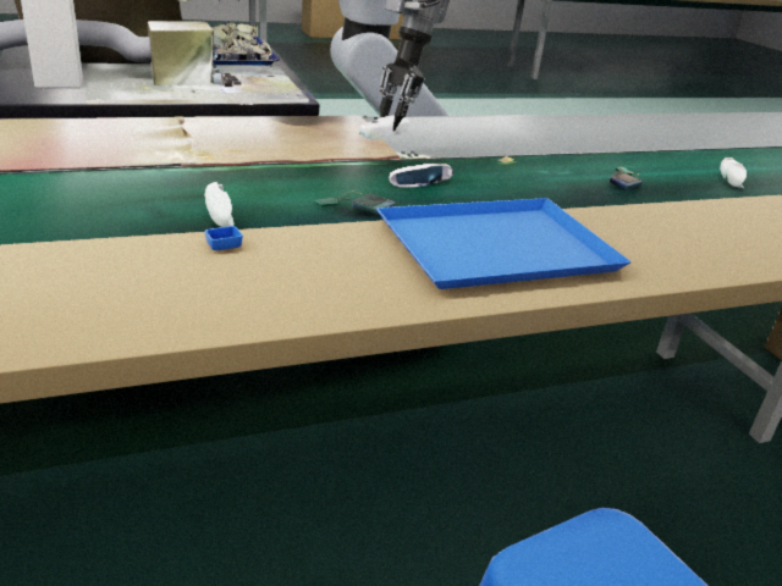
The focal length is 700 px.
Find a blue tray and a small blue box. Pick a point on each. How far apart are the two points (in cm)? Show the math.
Blue tray: pixel (486, 249), depth ~ 114.1 cm
Small blue box: pixel (230, 233), depth ~ 109.3 cm
Offset in the image plane ~ 40.5 cm
Depth offset = 114.1 - 109.3 = 4.8 cm
Distance = sqrt(offset in the image plane**2 + depth offset**2) = sqrt(40.5**2 + 4.8**2) = 40.8 cm
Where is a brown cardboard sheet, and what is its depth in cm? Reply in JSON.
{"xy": [276, 138], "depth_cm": 153.6}
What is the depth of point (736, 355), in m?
1.916
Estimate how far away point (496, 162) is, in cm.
155.6
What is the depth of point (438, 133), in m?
1.689
